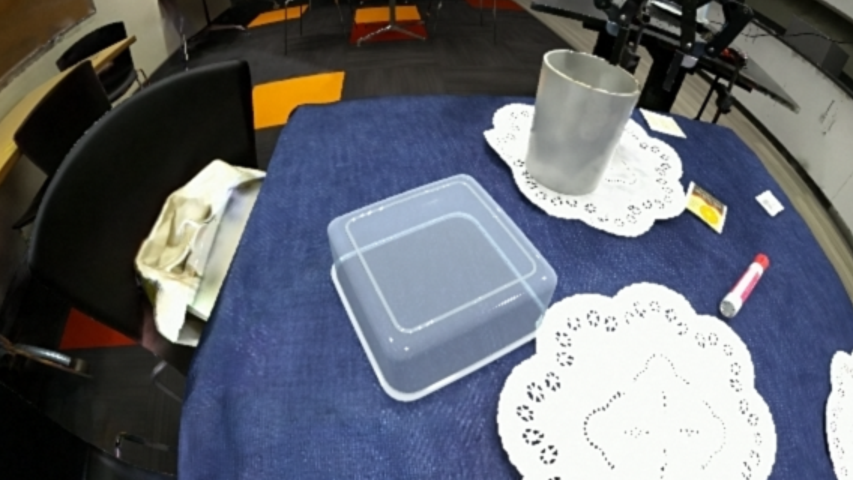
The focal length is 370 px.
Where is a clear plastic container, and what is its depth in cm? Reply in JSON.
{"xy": [437, 243], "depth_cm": 23.3}
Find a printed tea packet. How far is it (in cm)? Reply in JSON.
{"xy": [715, 215], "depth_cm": 35.7}
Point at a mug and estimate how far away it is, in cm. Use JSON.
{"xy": [605, 101], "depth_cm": 25.3}
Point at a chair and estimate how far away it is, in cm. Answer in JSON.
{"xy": [134, 171], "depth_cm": 40.6}
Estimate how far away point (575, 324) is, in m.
0.27
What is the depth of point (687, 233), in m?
0.33
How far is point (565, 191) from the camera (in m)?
0.34
